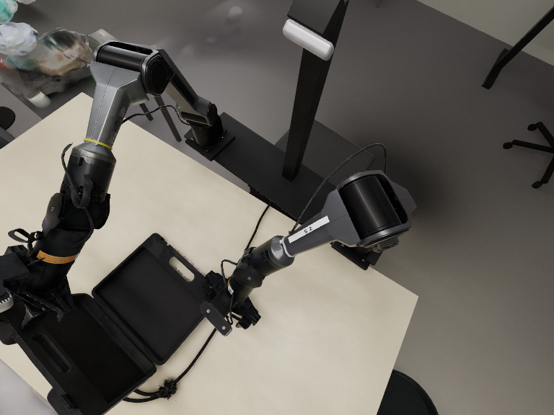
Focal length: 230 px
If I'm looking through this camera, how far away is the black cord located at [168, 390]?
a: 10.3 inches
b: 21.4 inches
b: 21.4 inches
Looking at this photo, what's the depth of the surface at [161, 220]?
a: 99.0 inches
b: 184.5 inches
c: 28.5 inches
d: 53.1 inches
c: 28.5 inches
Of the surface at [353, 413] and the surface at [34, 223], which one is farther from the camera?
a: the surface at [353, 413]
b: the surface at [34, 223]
b: the surface at [34, 223]
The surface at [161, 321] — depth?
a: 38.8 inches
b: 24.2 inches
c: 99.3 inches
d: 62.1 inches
b: 24.2 inches
